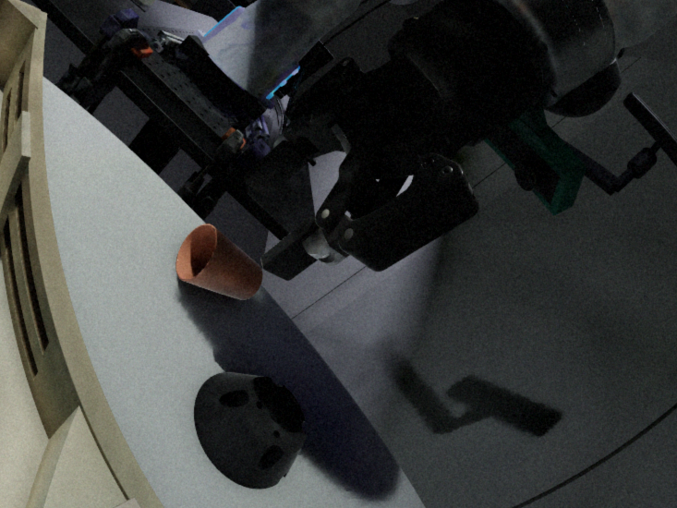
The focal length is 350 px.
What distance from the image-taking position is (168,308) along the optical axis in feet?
0.63

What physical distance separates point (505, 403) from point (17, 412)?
0.85 meters

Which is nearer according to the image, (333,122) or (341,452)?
(333,122)

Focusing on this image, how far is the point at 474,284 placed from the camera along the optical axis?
3.530ft

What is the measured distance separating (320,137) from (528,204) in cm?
118.2

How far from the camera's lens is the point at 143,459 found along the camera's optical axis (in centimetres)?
11.8

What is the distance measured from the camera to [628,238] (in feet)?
2.36

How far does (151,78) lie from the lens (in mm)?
356

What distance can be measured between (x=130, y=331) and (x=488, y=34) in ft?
0.74

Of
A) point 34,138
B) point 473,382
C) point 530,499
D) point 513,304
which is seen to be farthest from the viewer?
point 513,304

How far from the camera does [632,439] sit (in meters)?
0.42

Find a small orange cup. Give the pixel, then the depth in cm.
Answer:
(214, 261), 20.3 cm

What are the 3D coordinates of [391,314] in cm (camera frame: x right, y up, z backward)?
(19.6, -22.5, -127.5)

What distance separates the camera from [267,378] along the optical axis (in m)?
0.19

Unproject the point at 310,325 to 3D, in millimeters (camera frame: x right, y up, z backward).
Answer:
(-132, -340, -1634)

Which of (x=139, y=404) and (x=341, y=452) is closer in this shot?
(x=139, y=404)

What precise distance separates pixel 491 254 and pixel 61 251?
117.7 cm

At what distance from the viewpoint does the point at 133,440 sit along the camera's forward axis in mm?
120
